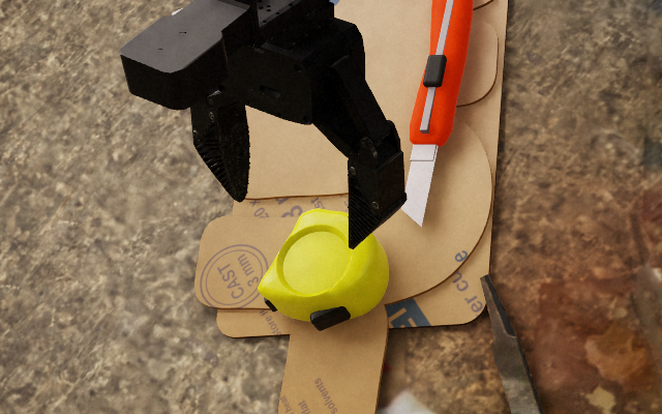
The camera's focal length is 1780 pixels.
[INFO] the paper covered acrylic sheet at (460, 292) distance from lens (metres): 1.22
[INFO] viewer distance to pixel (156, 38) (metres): 1.02
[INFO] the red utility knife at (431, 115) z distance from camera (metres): 1.27
